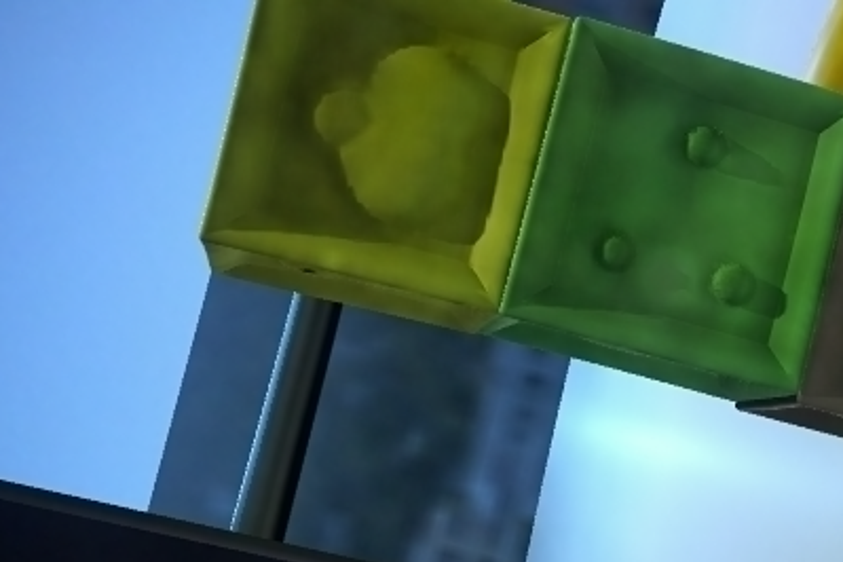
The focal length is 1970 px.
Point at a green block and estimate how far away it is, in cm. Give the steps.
Location: (721, 222)
Opposite edges: (535, 175), (830, 261)
Apparent span = sqrt((830 - 535)^2 + (261 - 175)^2) = 307 px
Actual span ≈ 5.4 cm
Distance = focal length * actual span / apparent span = 1970 * 5.4 / 307 = 34.7 cm
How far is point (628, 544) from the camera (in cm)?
81.2
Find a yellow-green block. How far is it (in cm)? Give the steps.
Location: (339, 186)
Opposite edges: (230, 105), (534, 178)
Apparent span = sqrt((534 - 230)^2 + (178 - 105)^2) = 313 px
Actual span ≈ 5.2 cm
Distance = focal length * actual span / apparent span = 1970 * 5.2 / 313 = 32.7 cm
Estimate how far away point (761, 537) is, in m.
0.583
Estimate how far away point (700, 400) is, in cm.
73.4
